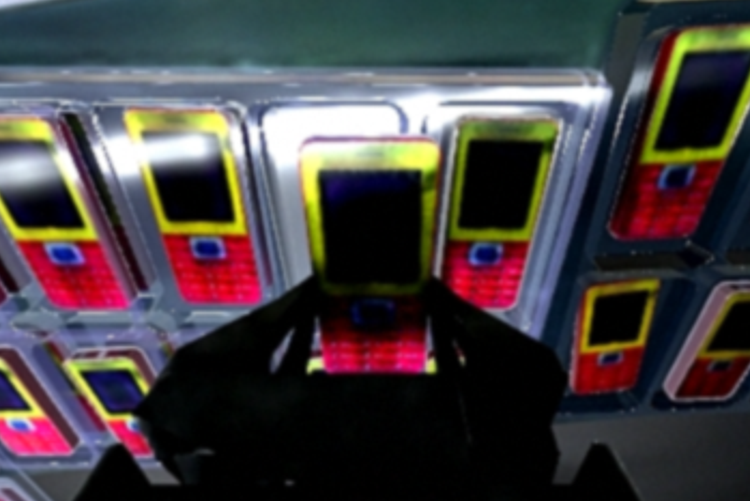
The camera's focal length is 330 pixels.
(1) How far should I advance the hand so its fingertips are level with the red phone seen at (501, 203) in cm?
Solution: About 4.4 cm.
(2) Is the red phone seen at (501, 203) on the gripper's line, within 3.8 cm? True or false?
Solution: False.
